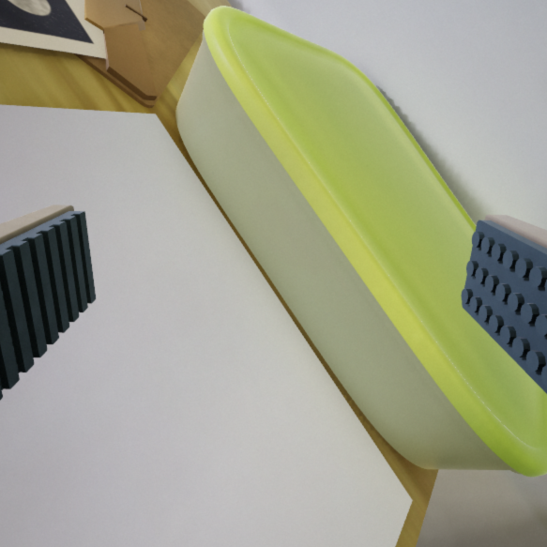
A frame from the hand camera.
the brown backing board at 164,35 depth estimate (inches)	14.1
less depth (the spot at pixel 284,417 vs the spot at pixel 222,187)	spot at pixel 284,417
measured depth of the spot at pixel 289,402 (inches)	9.3
